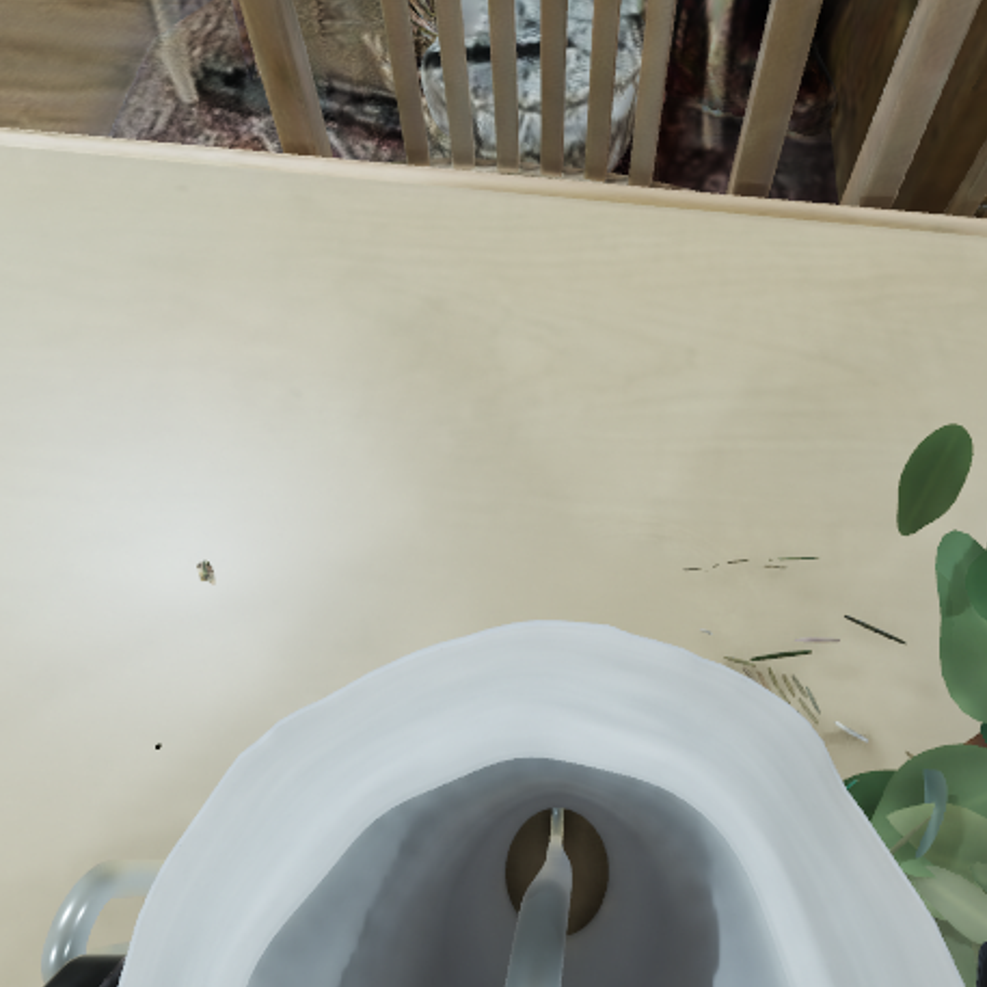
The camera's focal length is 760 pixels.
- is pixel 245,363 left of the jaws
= yep
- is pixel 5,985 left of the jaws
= yep
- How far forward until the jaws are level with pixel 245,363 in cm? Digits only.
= 32.8
